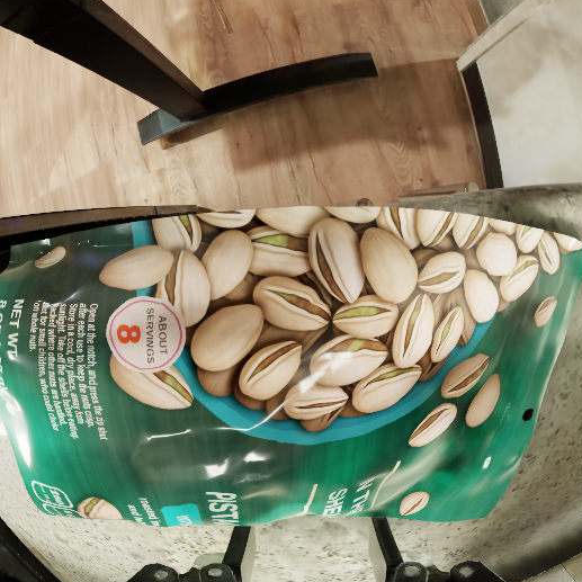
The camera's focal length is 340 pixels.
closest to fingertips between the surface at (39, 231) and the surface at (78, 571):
surface at (78, 571)
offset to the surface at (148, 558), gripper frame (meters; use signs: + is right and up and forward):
(-0.106, -0.058, 0.030)
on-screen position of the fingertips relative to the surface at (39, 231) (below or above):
below
